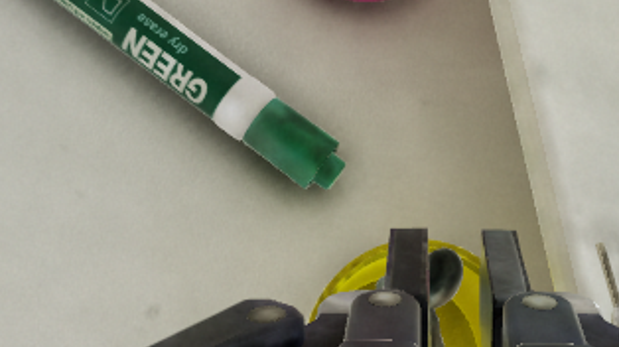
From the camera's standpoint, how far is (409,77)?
1.102 ft

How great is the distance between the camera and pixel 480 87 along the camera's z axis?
1.117 ft

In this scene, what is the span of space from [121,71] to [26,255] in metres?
0.063

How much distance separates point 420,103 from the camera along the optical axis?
33.3cm

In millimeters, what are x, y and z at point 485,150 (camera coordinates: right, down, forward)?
(58, -7, 331)

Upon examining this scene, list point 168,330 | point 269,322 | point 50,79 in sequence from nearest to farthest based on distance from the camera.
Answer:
point 269,322, point 168,330, point 50,79

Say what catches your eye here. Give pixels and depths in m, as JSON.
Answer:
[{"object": "green marker", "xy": [202, 77], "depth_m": 0.300}]

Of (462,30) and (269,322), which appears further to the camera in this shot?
(462,30)

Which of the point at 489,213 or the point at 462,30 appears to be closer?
the point at 489,213

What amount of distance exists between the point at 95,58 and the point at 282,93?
5.8cm

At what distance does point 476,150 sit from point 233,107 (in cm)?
8.4

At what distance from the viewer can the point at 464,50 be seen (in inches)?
13.59

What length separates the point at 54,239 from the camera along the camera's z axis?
290 millimetres

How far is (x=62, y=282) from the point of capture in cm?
28.6

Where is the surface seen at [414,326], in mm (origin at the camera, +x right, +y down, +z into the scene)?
(16, 24, 157)

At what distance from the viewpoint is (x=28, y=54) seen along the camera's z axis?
311mm

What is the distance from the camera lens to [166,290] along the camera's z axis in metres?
0.291

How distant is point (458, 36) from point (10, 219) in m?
0.156
